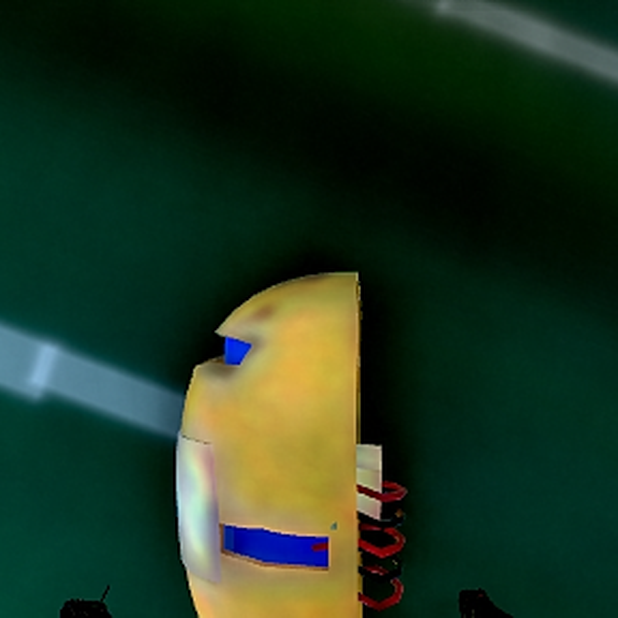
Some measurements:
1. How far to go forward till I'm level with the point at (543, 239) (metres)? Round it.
approx. 0.05 m
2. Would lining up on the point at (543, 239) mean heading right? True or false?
true
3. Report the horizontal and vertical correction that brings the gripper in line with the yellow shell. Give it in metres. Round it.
0.00 m to the right, then 0.04 m up
